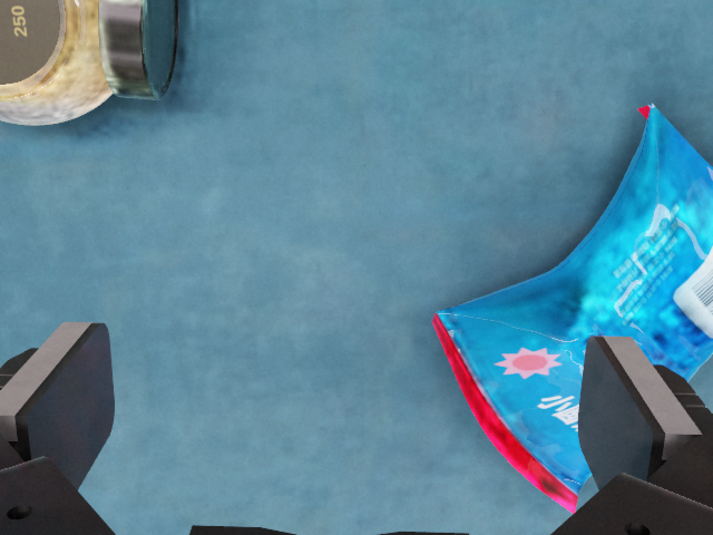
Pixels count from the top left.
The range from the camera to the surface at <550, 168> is 16.6 inches.
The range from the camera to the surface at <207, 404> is 18.5 inches.
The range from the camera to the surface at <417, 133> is 16.6 inches.
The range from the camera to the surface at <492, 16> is 15.9 inches.
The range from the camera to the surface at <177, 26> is 16.1 inches.
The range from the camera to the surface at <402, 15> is 16.0 inches.
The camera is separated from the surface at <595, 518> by 3.4 inches.
